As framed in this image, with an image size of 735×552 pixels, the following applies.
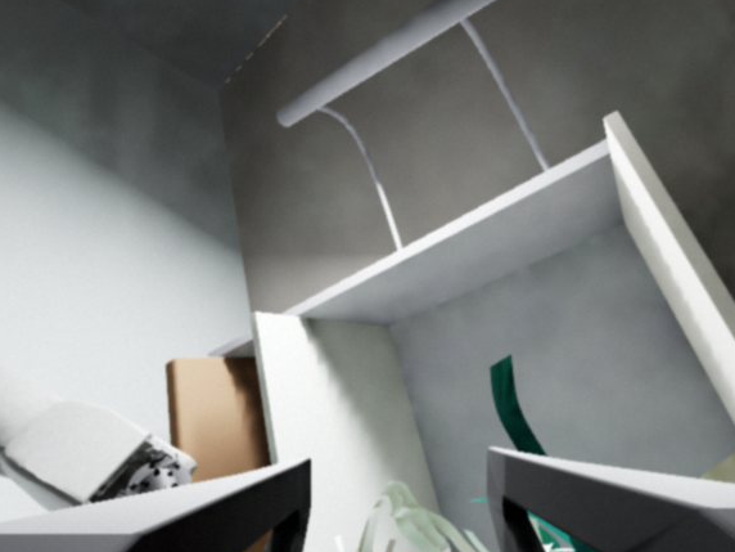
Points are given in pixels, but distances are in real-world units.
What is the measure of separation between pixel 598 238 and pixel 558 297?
120 millimetres

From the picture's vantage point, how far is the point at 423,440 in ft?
2.59

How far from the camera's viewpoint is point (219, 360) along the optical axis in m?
0.75

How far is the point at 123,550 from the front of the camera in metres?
0.04

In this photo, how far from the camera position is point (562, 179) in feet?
1.47

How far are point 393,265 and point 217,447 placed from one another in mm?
435

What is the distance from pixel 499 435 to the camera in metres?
0.70

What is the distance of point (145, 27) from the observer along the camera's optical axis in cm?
138.8

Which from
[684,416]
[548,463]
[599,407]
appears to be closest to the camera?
[548,463]

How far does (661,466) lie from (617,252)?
32.9 cm

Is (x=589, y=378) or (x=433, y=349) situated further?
(x=433, y=349)

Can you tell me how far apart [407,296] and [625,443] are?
41.1 cm

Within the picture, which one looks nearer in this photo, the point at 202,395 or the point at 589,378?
the point at 589,378

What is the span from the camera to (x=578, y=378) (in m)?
0.64

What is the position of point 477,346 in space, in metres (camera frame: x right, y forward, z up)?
(0.215, 0.754, -0.137)

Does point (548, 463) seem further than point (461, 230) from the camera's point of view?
No

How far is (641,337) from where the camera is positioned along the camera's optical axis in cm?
59.9

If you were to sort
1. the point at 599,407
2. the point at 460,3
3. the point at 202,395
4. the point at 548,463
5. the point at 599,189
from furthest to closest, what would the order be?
1. the point at 202,395
2. the point at 599,407
3. the point at 599,189
4. the point at 460,3
5. the point at 548,463

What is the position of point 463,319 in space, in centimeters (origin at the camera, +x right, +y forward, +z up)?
(19.4, 78.1, -8.8)

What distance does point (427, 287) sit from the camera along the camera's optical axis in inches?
27.25

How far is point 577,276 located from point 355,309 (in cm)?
39.2

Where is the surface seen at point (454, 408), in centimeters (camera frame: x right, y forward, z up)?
(17.2, 76.2, -25.8)

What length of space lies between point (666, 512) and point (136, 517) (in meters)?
0.06
